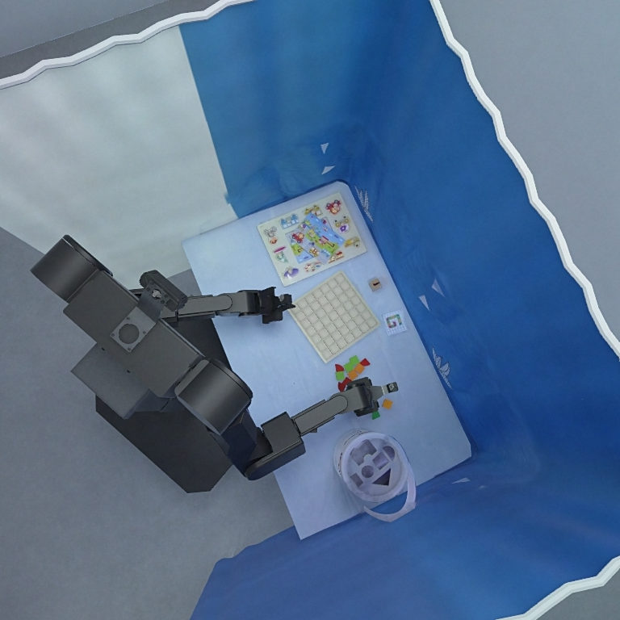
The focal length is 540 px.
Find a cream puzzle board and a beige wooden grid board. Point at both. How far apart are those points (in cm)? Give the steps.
Cream puzzle board: at (296, 242), depth: about 173.7 cm
Beige wooden grid board: at (320, 317), depth: about 170.1 cm
Gap across the image: about 25.3 cm
Depth gap = 173.7 - 170.1 = 3.6 cm
Total distance = sqrt(gap across the image^2 + depth gap^2) = sqrt(25.3^2 + 3.6^2) = 25.6 cm
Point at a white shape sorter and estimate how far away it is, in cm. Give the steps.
Location: (404, 469)
Opposite edges: (359, 435), (399, 517)
Apparent size = sqrt((399 - 359)^2 + (517 - 435)^2) = 91 px
Actual size: about 23.4 cm
Distance = focal length * actual size / apparent size = 540 * 23.4 / 91 = 138.9 cm
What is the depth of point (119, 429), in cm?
209.6
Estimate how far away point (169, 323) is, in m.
1.46
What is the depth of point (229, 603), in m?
1.36
